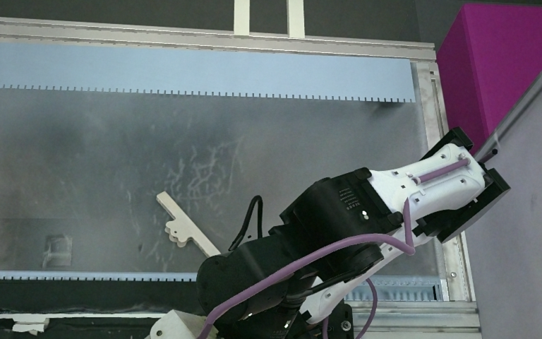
For this image, determine the depth of the white bag clip at (x=173, y=228). A rough figure will do. Don't use digits.
Answer:
One hundred centimetres.
In this picture, how far from the camera is point (x=294, y=87)? A rough figure will do. Don't use digits.
Answer:
One hundred sixteen centimetres.
Give me the depth of point (x=406, y=251). A rough figure will do. Don't use digits.
Answer:
Forty-eight centimetres.
